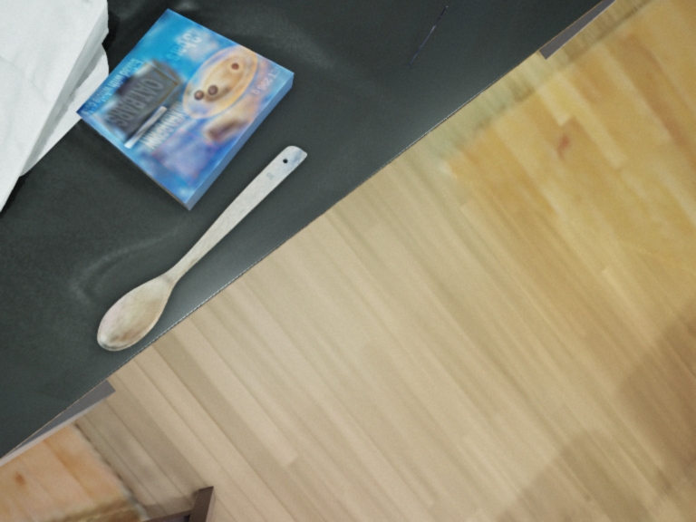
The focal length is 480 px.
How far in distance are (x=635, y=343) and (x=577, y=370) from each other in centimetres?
22.1

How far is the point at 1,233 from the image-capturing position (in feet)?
1.676

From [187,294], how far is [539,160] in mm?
1285

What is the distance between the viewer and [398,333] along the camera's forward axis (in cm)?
136.0

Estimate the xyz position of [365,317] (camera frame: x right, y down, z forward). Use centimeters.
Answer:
(5.0, 15.9, 134.6)

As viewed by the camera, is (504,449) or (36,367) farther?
(504,449)

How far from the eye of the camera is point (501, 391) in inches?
55.17

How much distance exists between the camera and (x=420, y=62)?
62.4 centimetres

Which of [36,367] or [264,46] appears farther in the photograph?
[264,46]

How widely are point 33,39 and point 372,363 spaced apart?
42.08 inches

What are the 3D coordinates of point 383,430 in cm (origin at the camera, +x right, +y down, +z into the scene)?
(9.9, 46.7, 132.5)

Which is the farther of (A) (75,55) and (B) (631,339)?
(B) (631,339)

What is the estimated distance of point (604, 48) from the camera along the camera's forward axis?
1.586 meters

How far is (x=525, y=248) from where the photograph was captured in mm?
1461

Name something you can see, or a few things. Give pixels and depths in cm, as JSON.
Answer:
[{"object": "blue flat box", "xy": [174, 124], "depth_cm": 52.1}, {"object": "wooden spoon", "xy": [121, 333], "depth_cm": 51.4}]

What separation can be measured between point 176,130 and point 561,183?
1310 mm

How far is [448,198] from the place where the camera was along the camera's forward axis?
1.429 metres

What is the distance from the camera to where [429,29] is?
63.0 centimetres
